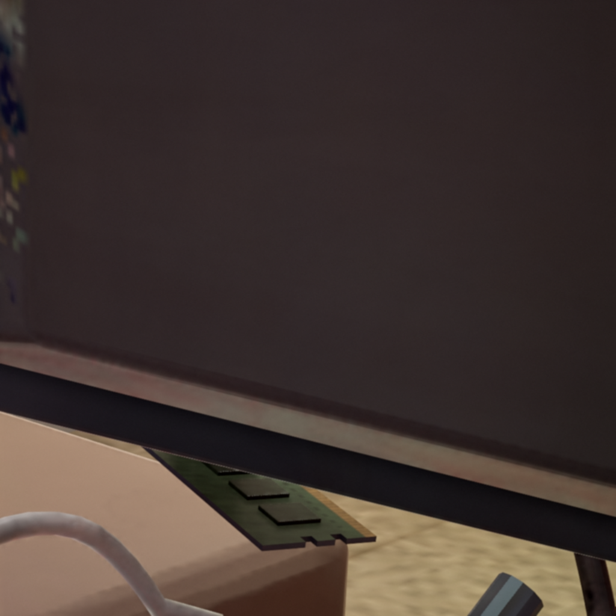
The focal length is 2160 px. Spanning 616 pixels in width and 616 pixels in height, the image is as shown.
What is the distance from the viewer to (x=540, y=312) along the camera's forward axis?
0.305m

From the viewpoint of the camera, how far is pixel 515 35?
11.54 inches

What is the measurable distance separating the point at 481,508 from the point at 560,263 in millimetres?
78

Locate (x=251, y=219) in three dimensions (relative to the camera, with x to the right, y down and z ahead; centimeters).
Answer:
(-0.8, -1.3, 32.3)

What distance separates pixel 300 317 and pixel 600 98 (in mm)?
61

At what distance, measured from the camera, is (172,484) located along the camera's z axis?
1922mm

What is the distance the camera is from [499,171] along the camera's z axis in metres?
0.301

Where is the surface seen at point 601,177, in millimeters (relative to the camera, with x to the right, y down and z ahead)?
(40, -18, 294)

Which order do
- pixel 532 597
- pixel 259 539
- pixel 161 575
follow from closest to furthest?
pixel 532 597, pixel 259 539, pixel 161 575

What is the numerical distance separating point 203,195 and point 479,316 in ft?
0.154

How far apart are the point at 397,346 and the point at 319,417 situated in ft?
0.071

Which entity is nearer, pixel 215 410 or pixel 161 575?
pixel 215 410

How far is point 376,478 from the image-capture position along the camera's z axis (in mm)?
375

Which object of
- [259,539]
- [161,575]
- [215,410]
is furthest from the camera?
[161,575]

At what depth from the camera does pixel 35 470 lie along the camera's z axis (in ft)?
6.323

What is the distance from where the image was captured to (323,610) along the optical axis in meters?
1.853

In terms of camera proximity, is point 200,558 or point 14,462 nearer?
point 200,558

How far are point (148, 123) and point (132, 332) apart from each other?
35mm

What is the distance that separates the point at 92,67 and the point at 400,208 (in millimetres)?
54

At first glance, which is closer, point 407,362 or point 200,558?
point 407,362

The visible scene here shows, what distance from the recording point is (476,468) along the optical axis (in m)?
0.333

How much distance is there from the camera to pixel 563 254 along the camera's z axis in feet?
0.985

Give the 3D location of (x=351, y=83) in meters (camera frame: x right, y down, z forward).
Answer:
(0.006, -0.032, 0.307)
